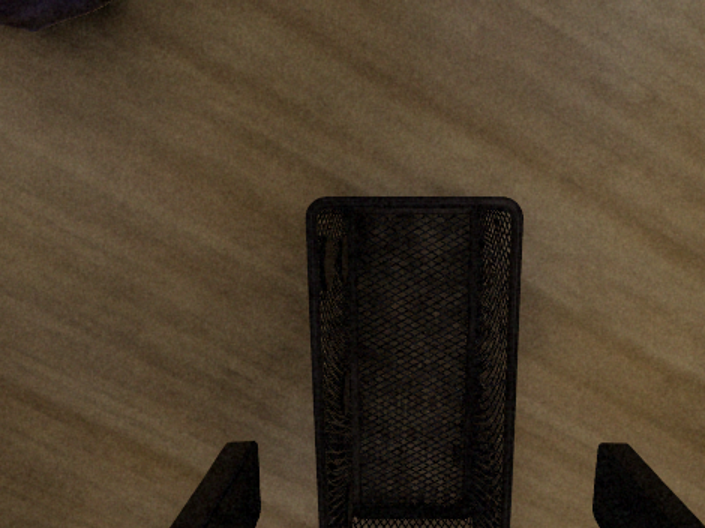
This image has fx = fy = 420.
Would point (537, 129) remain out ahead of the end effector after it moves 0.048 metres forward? Yes.
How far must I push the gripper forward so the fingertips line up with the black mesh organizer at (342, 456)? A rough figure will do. Looks like 0.04 metres.
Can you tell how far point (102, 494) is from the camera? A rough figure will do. I'd estimate 0.20 metres.
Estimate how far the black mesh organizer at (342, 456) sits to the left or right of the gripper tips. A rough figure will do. 0.03 metres left or so.
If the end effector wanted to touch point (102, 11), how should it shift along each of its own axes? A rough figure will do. Point (102, 11) is 0.12 metres left, 0.14 metres up and 0.07 metres forward.
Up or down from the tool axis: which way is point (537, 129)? In the gripper's frame, the vertical direction toward point (537, 129) is up.
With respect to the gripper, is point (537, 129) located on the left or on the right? Right, that's it.
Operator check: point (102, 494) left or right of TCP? Point (102, 494)? left.
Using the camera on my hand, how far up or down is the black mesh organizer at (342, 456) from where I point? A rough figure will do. Just 0.03 metres down.
